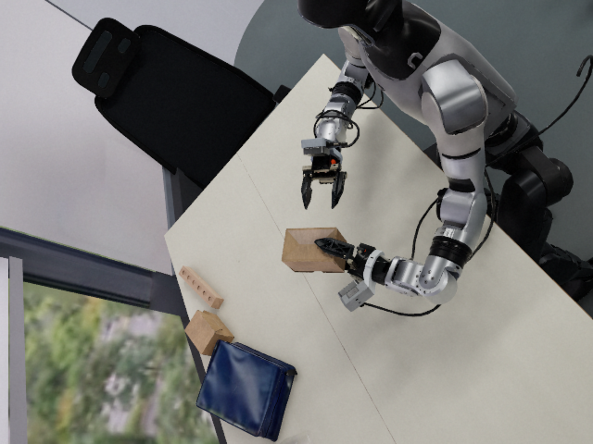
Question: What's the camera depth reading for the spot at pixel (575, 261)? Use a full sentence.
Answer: Looking through the camera, the spot at pixel (575, 261) is about 122 centimetres away.

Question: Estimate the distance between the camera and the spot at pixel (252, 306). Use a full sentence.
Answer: The spot at pixel (252, 306) has a depth from the camera of 118 centimetres.

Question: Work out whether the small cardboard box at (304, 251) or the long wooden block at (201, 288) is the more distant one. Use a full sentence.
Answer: As for the small cardboard box at (304, 251) and the long wooden block at (201, 288), the farther away is the long wooden block.

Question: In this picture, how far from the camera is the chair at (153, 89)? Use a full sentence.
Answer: The distance between the lens and the chair at (153, 89) is 207 centimetres.

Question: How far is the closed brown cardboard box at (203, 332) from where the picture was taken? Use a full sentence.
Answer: The camera is separated from the closed brown cardboard box at (203, 332) by 117 centimetres.

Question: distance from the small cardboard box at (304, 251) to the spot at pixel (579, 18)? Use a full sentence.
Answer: From the small cardboard box at (304, 251) to the spot at pixel (579, 18) it is 155 centimetres.

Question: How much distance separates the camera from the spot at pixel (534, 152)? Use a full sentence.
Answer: The spot at pixel (534, 152) lies at roughly 94 centimetres from the camera.

